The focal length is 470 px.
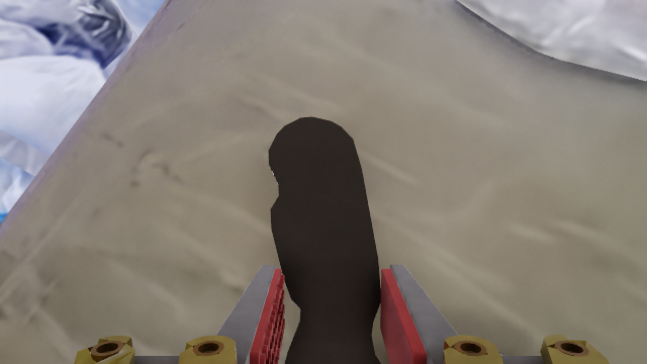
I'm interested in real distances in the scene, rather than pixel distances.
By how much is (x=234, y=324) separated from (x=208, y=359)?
2.5cm

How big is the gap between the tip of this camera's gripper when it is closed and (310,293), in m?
0.009

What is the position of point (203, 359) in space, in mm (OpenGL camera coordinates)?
(-22, -33, -88)

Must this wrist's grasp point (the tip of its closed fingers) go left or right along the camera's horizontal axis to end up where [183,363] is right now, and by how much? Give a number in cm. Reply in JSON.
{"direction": "left", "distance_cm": 2.9}

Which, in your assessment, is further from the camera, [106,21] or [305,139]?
[106,21]

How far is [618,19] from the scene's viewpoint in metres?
0.254

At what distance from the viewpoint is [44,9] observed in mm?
638

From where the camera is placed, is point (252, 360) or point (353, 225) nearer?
point (252, 360)

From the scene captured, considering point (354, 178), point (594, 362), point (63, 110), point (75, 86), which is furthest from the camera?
point (75, 86)

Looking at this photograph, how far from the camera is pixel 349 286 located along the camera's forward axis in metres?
0.161

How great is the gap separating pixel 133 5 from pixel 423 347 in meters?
0.487

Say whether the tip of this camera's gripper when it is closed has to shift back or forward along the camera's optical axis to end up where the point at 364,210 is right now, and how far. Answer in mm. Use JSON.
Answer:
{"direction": "forward", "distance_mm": 19}

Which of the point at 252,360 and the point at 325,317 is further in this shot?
the point at 325,317

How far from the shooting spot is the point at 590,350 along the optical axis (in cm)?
9.1

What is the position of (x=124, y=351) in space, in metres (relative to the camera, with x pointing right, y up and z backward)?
(-0.038, -0.033, -0.090)

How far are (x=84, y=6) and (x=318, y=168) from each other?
0.658 m

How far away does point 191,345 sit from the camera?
93 millimetres

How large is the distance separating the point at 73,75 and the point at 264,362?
60.8cm

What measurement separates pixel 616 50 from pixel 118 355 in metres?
0.284

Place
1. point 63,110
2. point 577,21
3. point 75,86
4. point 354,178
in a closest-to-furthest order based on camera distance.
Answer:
point 354,178, point 577,21, point 63,110, point 75,86

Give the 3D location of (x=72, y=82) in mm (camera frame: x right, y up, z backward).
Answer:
(-313, 124, -586)

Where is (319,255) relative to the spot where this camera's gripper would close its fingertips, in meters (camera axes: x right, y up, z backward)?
(-0.004, 0.013, -0.011)

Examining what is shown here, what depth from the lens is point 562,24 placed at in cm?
25.3

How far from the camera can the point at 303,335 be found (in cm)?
15.4

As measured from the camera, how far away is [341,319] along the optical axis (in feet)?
0.513

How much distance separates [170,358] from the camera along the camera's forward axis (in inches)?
3.81
